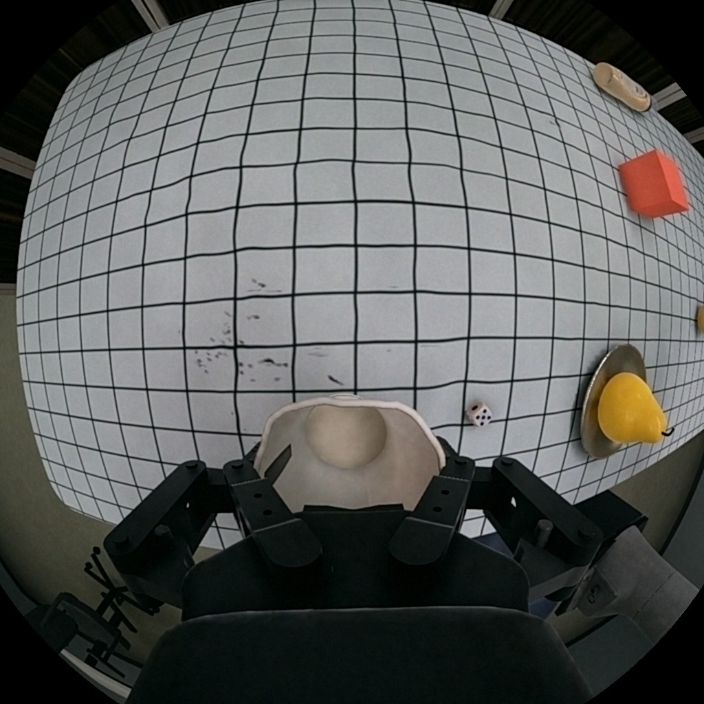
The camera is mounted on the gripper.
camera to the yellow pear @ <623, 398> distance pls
~19.9 cm
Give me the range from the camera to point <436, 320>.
~21.9 cm
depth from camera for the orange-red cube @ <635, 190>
~19.4 cm
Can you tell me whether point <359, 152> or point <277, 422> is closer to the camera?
Point <277, 422>
